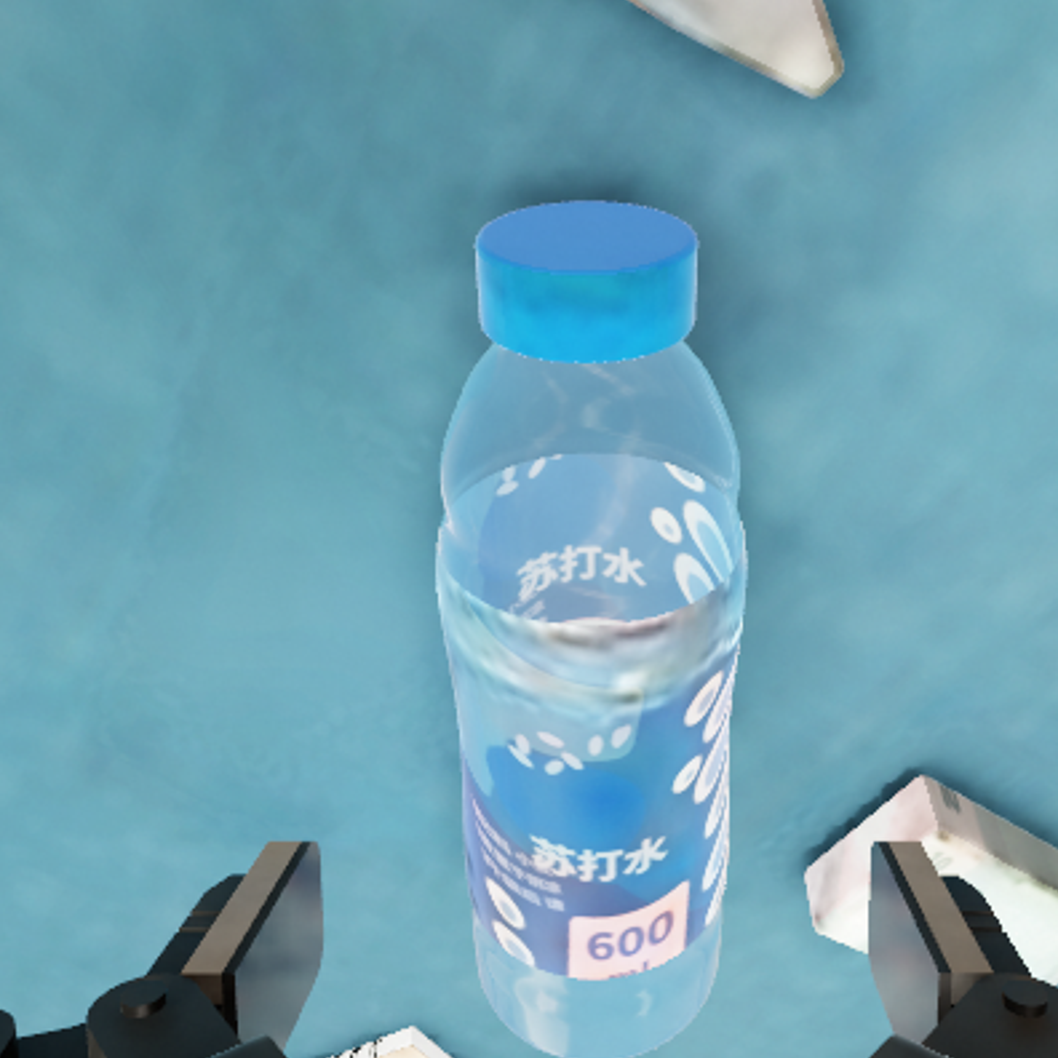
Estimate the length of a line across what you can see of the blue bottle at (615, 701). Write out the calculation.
Actual span ≈ 6.0 cm
Edge pixels: (457, 703), (731, 700)
Apparent span = √((731 - 457)² + (703 - 700)²) = 274 px
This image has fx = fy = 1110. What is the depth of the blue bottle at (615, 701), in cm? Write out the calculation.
Distance from the camera = focal length × actual span / apparent span = 1110 × 6.0 / 274 = 24.3 cm
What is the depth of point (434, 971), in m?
0.373
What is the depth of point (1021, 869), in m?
0.316
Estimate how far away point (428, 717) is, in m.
0.313
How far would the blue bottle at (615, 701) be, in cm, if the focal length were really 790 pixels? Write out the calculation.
Distance from the camera = focal length × actual span / apparent span = 790 × 6.0 / 274 = 17.3 cm
